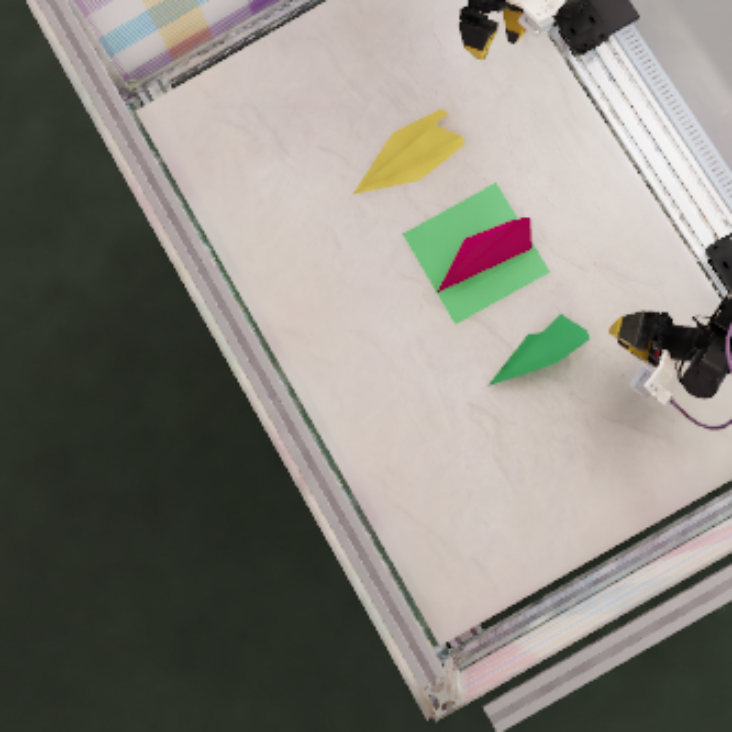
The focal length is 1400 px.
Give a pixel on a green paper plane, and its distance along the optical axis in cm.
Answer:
(563, 328), 239.2 cm

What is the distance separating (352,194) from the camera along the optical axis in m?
2.498

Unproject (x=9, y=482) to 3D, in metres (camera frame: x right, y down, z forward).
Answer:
(-0.828, 0.271, 3.219)

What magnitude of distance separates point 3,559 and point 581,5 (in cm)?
177.3

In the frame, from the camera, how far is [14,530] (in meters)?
3.198

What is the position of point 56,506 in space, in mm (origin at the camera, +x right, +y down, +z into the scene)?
(-716, 325, 3202)

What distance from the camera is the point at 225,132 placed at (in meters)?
2.537

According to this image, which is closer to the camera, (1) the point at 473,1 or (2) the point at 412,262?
(1) the point at 473,1

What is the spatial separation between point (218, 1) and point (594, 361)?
0.938 metres

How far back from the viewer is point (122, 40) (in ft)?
8.105

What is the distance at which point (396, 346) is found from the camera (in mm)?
2446

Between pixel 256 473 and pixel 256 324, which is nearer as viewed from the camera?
pixel 256 324

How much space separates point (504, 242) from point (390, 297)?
0.222 m

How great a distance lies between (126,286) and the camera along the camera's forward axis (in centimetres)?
328.7

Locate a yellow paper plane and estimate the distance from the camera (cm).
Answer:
[416,154], 248.7 cm

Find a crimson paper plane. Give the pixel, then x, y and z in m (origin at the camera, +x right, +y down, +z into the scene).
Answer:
[469,256], at (0.177, -0.188, 2.401)

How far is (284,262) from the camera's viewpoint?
8.155 ft

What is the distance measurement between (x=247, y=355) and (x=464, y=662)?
3.474ft

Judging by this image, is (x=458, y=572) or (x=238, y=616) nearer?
(x=458, y=572)

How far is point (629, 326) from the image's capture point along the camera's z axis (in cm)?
226.4
